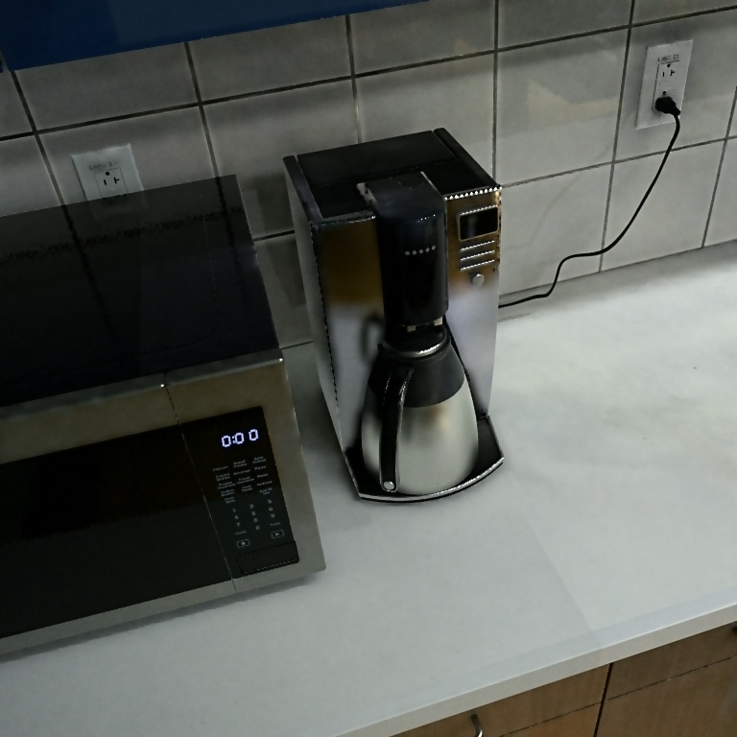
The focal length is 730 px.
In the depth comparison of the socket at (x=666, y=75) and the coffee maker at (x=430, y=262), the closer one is the coffee maker.
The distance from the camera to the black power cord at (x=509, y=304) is 1.175 m.
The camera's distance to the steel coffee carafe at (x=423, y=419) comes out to 0.846 m.
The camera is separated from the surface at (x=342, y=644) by 0.777 m.
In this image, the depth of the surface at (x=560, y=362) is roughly 1.104 m.
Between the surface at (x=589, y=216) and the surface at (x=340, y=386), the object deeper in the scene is the surface at (x=589, y=216).
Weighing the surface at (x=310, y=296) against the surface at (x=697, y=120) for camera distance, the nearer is the surface at (x=310, y=296).
